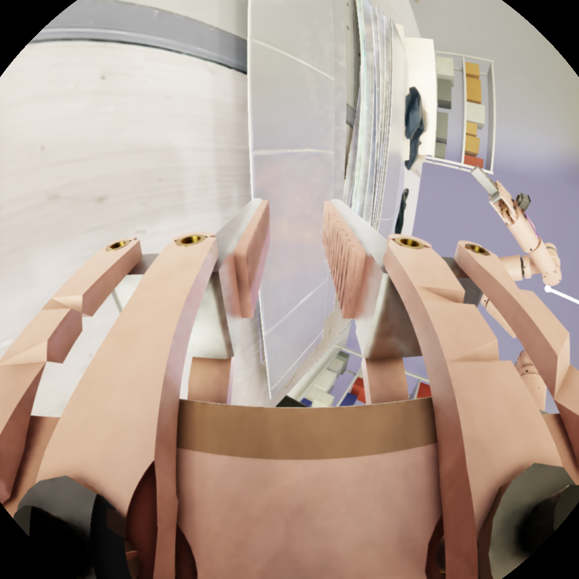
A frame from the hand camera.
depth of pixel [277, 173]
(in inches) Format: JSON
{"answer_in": 5.0}
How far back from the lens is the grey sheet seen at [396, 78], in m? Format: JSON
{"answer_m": 0.214}
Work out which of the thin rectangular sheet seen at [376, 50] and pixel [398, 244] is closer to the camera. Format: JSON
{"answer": "pixel [398, 244]"}
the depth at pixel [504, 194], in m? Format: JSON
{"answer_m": 0.323}
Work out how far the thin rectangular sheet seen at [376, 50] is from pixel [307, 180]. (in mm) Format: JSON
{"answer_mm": 206}
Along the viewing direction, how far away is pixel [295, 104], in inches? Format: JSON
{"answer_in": 4.7}
